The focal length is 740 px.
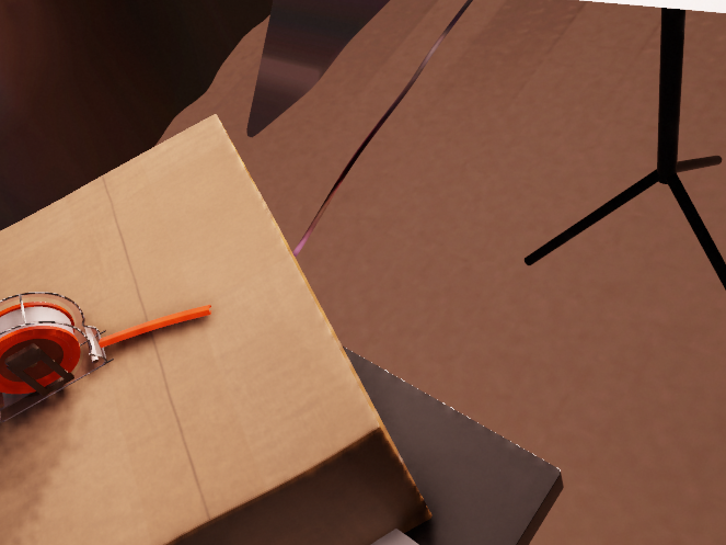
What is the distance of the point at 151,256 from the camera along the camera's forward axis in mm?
457

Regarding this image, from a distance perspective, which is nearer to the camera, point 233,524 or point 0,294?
point 233,524

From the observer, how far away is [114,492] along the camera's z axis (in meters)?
0.364

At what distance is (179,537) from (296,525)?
0.063m

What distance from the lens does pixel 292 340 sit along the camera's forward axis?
38.9 cm

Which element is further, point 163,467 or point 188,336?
point 188,336

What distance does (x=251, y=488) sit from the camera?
34.6 centimetres

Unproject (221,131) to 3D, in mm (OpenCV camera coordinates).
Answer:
(-99, -99, 511)

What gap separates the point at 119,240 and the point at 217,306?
0.102 metres

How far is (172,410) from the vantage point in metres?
0.384

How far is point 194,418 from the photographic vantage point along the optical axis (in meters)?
0.377

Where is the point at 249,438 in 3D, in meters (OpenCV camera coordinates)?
(-0.056, 0.081, 0.362)

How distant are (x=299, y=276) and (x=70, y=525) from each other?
173 millimetres

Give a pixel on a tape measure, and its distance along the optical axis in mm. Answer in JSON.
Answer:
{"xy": [42, 330], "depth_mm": 380}

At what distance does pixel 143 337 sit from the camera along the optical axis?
0.419 m

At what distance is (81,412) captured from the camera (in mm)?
399

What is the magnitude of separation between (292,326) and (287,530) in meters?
0.103

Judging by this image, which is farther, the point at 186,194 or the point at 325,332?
the point at 186,194
